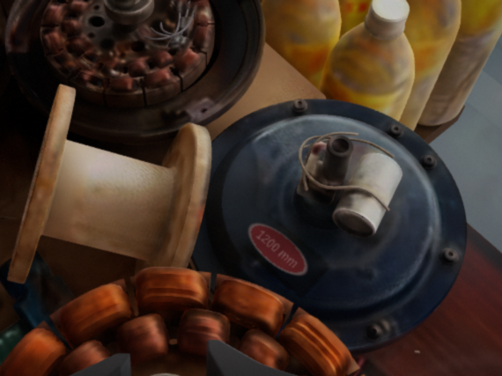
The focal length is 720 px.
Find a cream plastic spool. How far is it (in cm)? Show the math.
Pixel: (122, 205)
Endpoints: (31, 181), (199, 226)
Apparent size = √((199 - 31)² + (226 - 181)²) = 174 px
True size ≈ 9.4 cm
Depth = focal length · true size / apparent size = 720 · 9.4 / 174 = 38.9 cm
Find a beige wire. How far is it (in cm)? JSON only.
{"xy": [320, 138], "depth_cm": 42.9}
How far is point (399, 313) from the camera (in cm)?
43.9
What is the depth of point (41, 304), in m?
0.46
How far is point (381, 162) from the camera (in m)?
0.41
